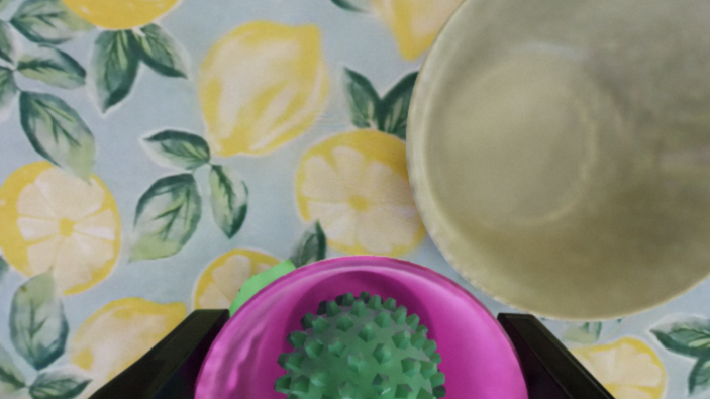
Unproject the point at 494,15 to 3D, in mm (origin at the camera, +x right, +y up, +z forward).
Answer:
(59, 77, 139)

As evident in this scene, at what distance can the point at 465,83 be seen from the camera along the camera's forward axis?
6.72 inches

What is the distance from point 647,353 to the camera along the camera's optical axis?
199 mm

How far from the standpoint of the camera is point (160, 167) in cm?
19.3

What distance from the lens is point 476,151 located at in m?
0.179

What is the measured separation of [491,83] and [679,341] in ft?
0.654

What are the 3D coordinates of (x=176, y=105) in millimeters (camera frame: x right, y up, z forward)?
(-100, 52, 189)

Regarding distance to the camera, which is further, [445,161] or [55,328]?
[55,328]

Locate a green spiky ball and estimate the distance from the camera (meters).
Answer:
[379,372], 0.059 meters

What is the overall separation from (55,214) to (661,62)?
32.5 centimetres

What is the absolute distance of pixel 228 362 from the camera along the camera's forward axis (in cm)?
6.2

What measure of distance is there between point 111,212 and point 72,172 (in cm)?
3.1

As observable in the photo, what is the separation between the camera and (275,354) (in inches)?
3.31

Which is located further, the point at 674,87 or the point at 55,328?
the point at 55,328

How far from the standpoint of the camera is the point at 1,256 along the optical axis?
199 mm

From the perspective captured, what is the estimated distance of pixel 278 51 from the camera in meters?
0.185

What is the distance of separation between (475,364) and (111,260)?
213 mm

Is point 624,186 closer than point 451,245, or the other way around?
point 451,245
